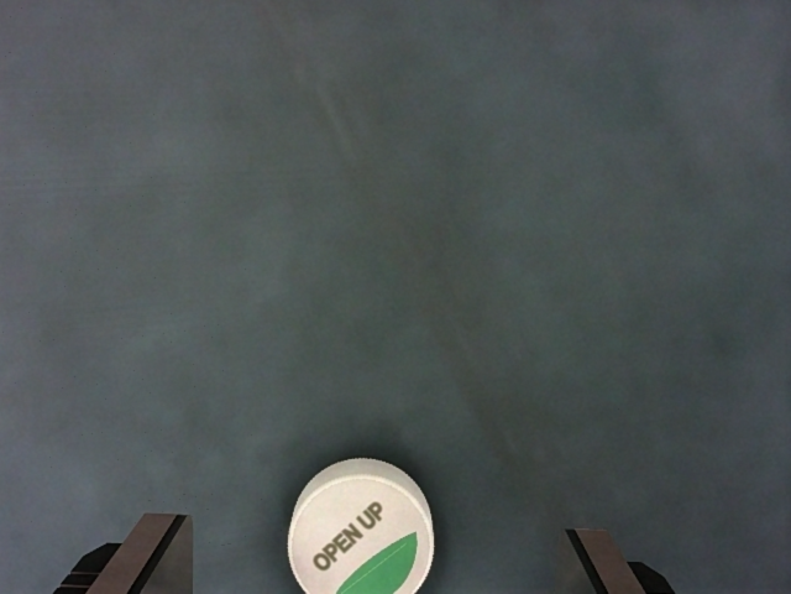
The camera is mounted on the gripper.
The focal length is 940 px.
Prompt: Check whether the point at (1,498) sits less than 25 cm away from the jaw tips.
Response: Yes.

Prompt: Check whether the small white cylinder sits less than 3 cm away from the jaw tips.
Response: No.

Prompt: Check whether the point at (738,568) sits less than 20 cm away from the jaw tips.
Response: Yes.

Prompt: Check whether the point at (653,194) sits less than 30 cm away from the jaw tips.
Response: Yes.

